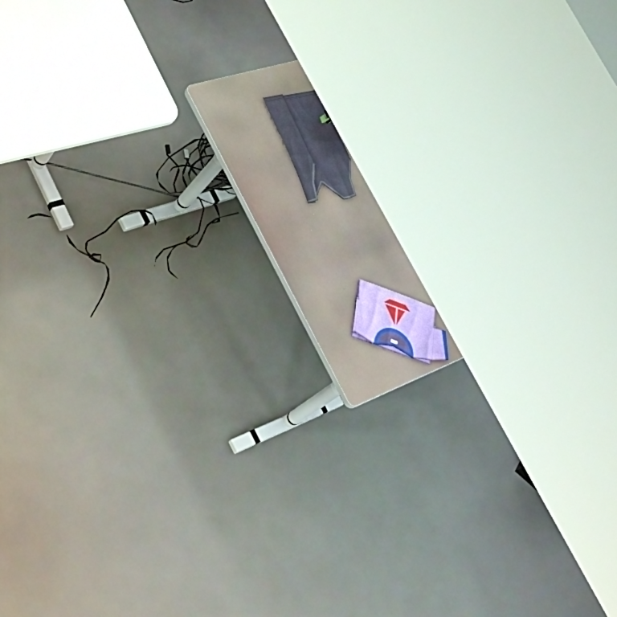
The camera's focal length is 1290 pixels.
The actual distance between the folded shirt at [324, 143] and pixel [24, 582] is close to 5.9ft.
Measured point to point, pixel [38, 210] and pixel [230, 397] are 3.3ft apart.
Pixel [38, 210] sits 16.0ft from the camera.
